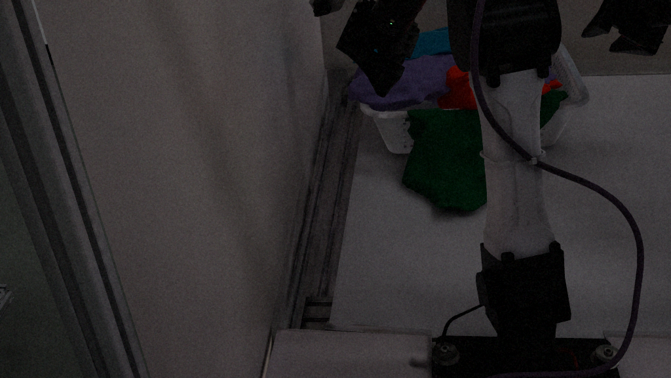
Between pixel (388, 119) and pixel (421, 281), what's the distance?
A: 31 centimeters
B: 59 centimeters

A: 31 centimeters

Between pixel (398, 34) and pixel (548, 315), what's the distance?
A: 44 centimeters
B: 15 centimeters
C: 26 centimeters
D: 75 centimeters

A: 44 centimeters

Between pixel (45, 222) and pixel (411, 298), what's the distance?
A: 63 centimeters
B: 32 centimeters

A: 63 centimeters

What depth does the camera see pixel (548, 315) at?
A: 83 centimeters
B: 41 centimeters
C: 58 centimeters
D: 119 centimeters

A: 83 centimeters

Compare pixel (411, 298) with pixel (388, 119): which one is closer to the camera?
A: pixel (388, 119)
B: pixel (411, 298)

B: pixel (411, 298)

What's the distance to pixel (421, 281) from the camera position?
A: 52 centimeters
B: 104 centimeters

B: 104 centimeters

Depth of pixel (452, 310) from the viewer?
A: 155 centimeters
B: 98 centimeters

B: 98 centimeters

